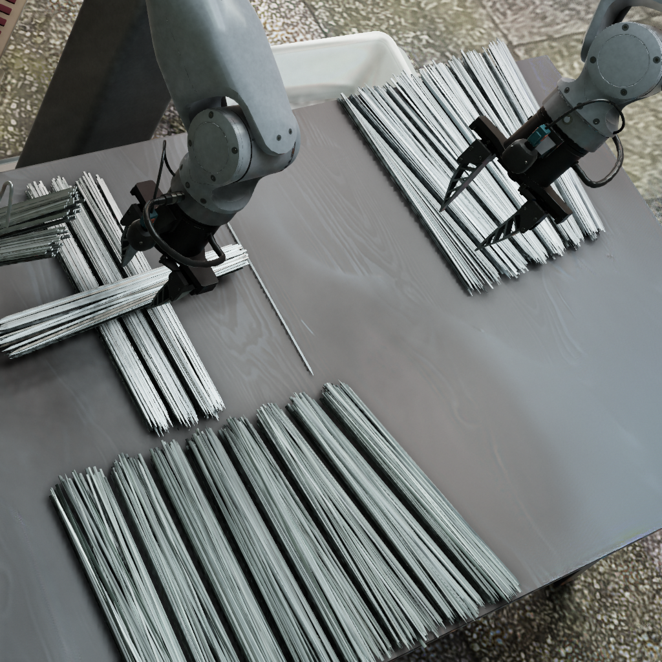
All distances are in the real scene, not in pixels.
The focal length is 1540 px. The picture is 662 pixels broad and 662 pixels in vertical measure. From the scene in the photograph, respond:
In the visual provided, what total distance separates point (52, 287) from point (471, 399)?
530 millimetres

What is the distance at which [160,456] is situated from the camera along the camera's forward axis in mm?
1664

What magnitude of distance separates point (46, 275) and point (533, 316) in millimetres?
647

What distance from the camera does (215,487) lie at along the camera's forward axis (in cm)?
167.6

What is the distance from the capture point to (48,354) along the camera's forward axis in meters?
1.693

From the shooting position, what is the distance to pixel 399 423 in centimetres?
183.8

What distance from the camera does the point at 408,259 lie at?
1979mm

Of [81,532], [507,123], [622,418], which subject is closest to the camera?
[81,532]

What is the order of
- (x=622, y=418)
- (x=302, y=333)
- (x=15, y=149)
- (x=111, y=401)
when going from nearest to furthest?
(x=111, y=401), (x=302, y=333), (x=622, y=418), (x=15, y=149)

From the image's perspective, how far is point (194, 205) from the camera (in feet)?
5.222

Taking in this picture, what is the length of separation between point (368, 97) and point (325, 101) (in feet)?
2.292

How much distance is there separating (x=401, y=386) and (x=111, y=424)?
14.85 inches

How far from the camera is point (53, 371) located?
5.527ft

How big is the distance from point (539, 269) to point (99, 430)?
2.254 ft

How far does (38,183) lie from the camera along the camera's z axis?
1.806 meters

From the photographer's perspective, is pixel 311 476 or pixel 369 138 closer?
pixel 311 476

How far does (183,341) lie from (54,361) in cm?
15.1

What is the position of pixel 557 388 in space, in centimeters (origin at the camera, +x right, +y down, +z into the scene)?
(28.9, 7.4, 196.8)

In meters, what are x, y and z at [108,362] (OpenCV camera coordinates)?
(-0.248, 0.035, 1.718)

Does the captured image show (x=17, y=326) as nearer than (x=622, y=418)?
Yes

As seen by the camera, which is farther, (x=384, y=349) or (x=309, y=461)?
(x=384, y=349)

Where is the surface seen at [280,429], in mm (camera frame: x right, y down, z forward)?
(-57, 112, 1746)

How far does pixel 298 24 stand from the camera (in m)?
2.846
